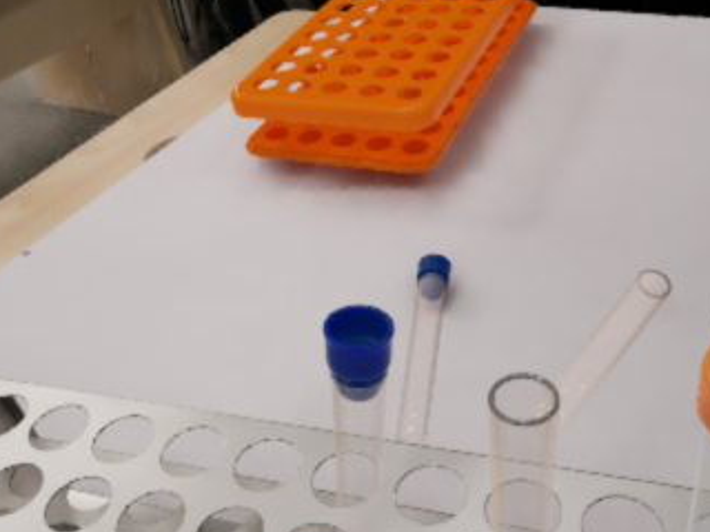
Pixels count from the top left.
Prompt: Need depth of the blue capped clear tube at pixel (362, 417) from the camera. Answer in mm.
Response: 187

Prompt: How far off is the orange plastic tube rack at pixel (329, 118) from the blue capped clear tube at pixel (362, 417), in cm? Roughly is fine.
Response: 28

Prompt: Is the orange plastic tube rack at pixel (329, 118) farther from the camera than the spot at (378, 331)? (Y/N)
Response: Y

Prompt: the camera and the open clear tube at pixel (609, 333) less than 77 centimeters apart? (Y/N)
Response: Y

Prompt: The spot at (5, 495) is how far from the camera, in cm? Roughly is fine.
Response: 26

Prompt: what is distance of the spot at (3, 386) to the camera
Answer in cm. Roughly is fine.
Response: 26

